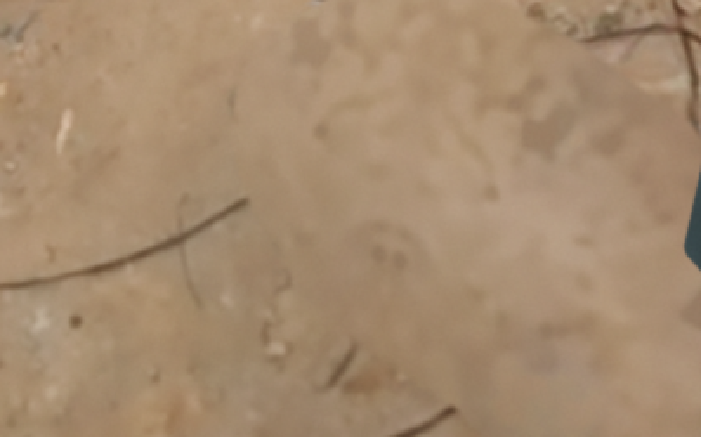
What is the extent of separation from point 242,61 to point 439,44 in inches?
3.56

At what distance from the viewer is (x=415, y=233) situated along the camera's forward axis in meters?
0.337

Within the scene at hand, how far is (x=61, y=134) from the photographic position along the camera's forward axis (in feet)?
1.135

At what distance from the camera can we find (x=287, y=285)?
0.332 metres

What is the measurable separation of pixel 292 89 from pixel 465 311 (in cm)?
12.4

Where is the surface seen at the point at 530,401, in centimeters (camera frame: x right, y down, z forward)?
(7.3, 7.5, 32.5)

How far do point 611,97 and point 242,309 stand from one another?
18.8 centimetres

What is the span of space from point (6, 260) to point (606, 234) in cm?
25.8

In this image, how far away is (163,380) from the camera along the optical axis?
32.4 cm

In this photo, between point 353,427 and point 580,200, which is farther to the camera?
point 580,200

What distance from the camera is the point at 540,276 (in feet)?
1.096

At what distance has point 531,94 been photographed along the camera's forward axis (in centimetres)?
34.9

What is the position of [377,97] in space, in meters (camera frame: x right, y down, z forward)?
(0.012, -0.054, 0.348)

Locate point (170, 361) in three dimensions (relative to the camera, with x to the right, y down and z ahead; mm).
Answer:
(-75, 59, 326)

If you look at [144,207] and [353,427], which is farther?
[144,207]

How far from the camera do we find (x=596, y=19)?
1.161 ft

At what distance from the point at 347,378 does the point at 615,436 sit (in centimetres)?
11.0

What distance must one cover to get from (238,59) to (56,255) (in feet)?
0.386

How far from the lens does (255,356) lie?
1.066 ft

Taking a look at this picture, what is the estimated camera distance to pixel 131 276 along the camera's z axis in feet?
1.095
